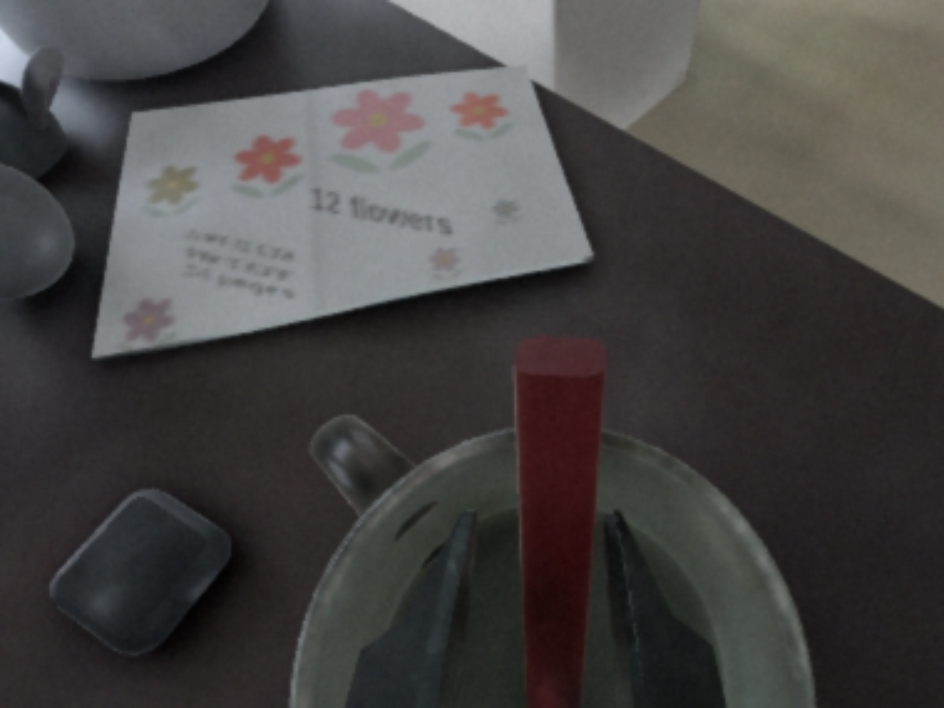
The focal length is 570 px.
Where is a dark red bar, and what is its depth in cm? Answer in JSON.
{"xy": [542, 470], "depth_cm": 11.1}
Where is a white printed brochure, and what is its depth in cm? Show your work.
Position in the image: (199, 237)
Edges: (112, 238), (553, 149)
Size in the image = sqrt((553 - 112)^2 + (238 - 149)^2) = 450 px
True size ≈ 20.9 cm
Depth = focal length * true size / size in the image = 570 * 20.9 / 450 = 26.5 cm
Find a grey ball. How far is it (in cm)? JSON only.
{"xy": [1, 234], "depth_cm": 21.8}
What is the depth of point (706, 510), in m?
0.12
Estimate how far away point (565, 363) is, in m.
0.10
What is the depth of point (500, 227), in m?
0.26
